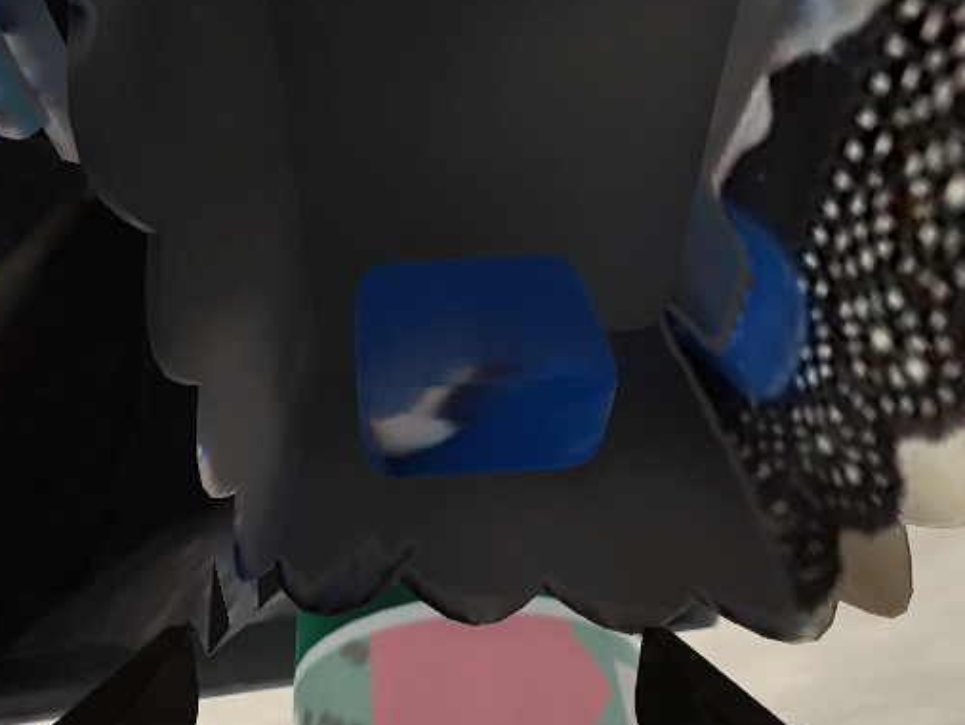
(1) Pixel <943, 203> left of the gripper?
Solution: no
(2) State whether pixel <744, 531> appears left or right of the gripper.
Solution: right
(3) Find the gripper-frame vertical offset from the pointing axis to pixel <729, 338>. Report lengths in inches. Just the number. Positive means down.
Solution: -0.6
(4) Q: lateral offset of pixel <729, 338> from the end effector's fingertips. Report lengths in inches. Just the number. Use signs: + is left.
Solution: -2.7
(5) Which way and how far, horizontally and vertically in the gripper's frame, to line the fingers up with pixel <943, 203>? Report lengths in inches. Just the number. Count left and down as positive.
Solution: -2.9, -2.2
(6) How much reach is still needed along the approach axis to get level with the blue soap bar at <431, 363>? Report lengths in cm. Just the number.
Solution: 5.1
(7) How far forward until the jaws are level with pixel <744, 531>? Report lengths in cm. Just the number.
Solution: 5.5
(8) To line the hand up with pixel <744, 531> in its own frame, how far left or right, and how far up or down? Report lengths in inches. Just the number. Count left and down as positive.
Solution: -2.8, 0.8
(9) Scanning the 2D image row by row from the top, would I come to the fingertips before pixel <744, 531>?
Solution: no
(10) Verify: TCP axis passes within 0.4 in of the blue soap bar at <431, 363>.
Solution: no
